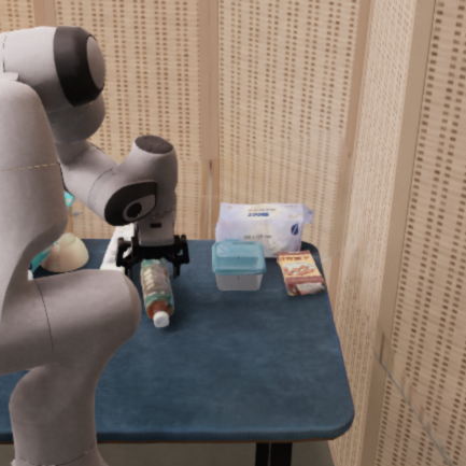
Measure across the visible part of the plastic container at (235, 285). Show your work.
Physical size ≈ 9.3 cm
Edge pixels: (217, 281), (260, 282)
Size in pixels = √((260 − 217)² + (282 − 281)²) = 43 px
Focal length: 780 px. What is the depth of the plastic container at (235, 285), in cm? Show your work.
Depth = focal length × physical size / size in pixels = 780 × 9.3 / 43 = 168.7 cm
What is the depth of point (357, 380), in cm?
197.8
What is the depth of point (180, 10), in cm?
224.1
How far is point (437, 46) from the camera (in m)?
1.41
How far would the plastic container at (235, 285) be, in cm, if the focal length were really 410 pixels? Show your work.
Depth = focal length × physical size / size in pixels = 410 × 9.3 / 43 = 88.7 cm
